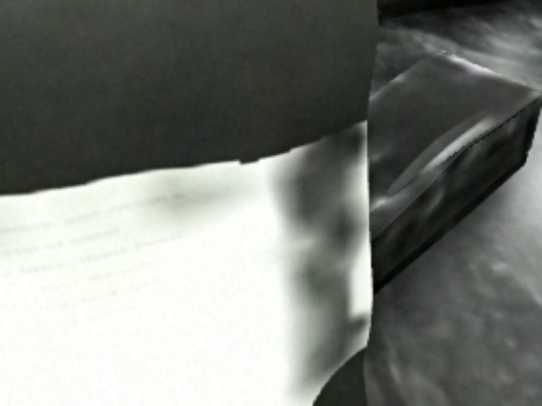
Judging by eye, the small black bag at (x=111, y=146) is 3 inches from the camera.
Judging by eye, the surface at (x=401, y=255) is 8 inches from the camera.
Judging by eye, the surface at (x=72, y=206) is 3 inches from the camera.
Judging by eye, the surface at (x=298, y=59) is 4 inches from the camera.
Judging by eye, the surface at (x=181, y=274) is 4 inches from the camera.
Judging by eye, the surface at (x=18, y=335) is 4 inches from the camera.
The estimated depth of the surface at (x=348, y=239) from the camera is 4 inches.
